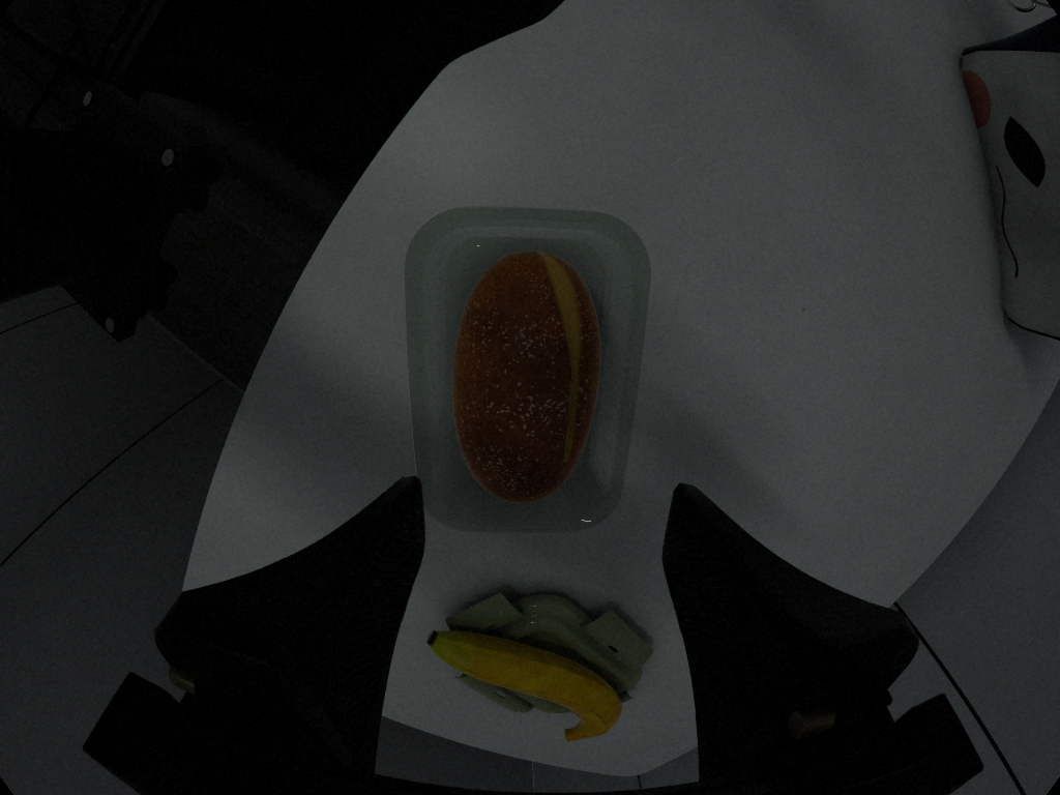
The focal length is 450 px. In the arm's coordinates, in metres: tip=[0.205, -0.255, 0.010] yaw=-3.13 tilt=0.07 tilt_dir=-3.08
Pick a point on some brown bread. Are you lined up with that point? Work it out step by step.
Brown bread: pixel (502, 385)
Spot straight below the gripper: (534, 410)
Error right in the image: about -0.012 m
Error up in the image: about 0.009 m
Image right, in the arm's axes = (cos(yaw), sin(yaw)) = (cos(-3.13), sin(-3.13)) = (-1.000, -0.012)
Image up, in the arm's axes = (-sin(yaw), cos(yaw)) = (0.012, -1.000)
Move = error right * image right + error up * image up = -0.012 * (-1.000, -0.012) + 0.009 * (0.012, -1.000) = (0.012, -0.009) m
Goal = tip + move = (0.205, -0.255) + (0.012, -0.009) = (0.217, -0.264) m
Length of the move = sqrt(0.012^2 + (-0.009)^2) = 0.015 m
Lined up (within 0.02 m)? 0.015 < 0.02, so yes
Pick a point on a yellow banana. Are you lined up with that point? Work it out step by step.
Yellow banana: pixel (470, 650)
Spot straight below the gripper: (534, 410)
Error right in the image: about -0.032 m
Error up in the image: about -0.173 m
Image right, in the arm's axes = (cos(yaw), sin(yaw)) = (cos(-3.13), sin(-3.13)) = (-1.000, -0.012)
Image up, in the arm's axes = (-sin(yaw), cos(yaw)) = (0.012, -1.000)
Move = error right * image right + error up * image up = -0.032 * (-1.000, -0.012) + (-0.173) * (0.012, -1.000) = (0.030, 0.173) m
Goal = tip + move = (0.205, -0.255) + (0.030, 0.173) = (0.235, -0.082) m
Length of the move = sqrt(0.030^2 + 0.173^2) = 0.176 m
Lined up (within 0.02 m)? 0.176 >= 0.02, so no
